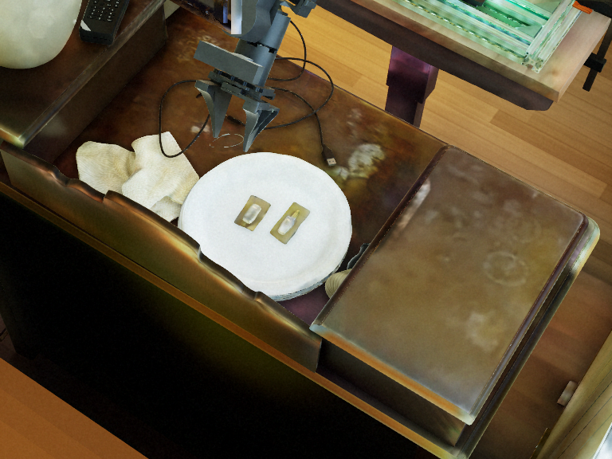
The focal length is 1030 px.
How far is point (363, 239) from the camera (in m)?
1.58
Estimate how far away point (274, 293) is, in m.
1.48
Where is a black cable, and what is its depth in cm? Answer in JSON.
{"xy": [329, 155], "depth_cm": 165.3}
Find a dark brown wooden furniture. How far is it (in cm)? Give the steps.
Position in the image: (499, 259)
Edge pixels: (376, 399), (514, 176)
Size in the image = √((514 − 376)² + (399 − 176)²) = 262 px
Physical size ≈ 38.6 cm
Distance from the camera = focal length × physical size ÷ size in the image = 1030 × 38.6 ÷ 262 = 151.7 cm
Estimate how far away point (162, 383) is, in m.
1.94
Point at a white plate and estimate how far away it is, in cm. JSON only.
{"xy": [215, 224], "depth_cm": 155.7}
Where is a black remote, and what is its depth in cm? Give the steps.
Position in the image: (100, 26)
Edge pixels: (84, 12), (119, 25)
Size in the image = √((119 − 84)² + (25 − 12)²) = 37 px
Physical size ≈ 5.8 cm
Distance from the camera = focal length × physical size ÷ size in the image = 1030 × 5.8 ÷ 37 = 161.5 cm
